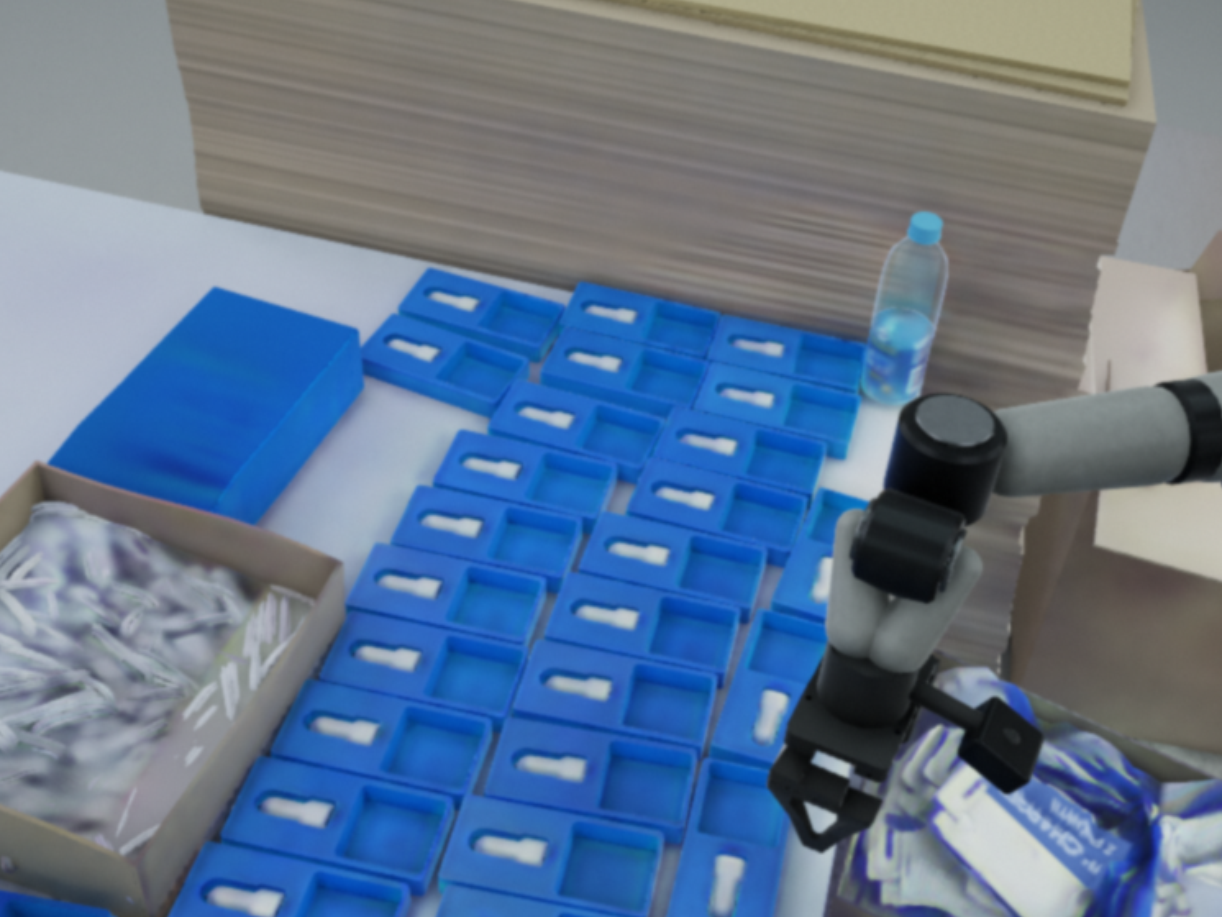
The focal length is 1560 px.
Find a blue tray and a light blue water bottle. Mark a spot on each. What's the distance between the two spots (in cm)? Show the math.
Blue tray: pixel (473, 591), depth ≈ 141.4 cm
Light blue water bottle: pixel (917, 291), depth ≈ 153.6 cm
Offset across the image ≈ 51.0 cm
Depth offset = 153.6 − 141.4 = 12.2 cm
Distance = √(offset across the image² + depth offset²) = √(51.0² + 12.2²) = 52.4 cm
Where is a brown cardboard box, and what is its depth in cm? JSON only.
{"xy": [28, 837], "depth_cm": 111.5}
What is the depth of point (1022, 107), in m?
1.48
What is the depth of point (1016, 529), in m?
1.85
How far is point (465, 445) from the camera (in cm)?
151.5
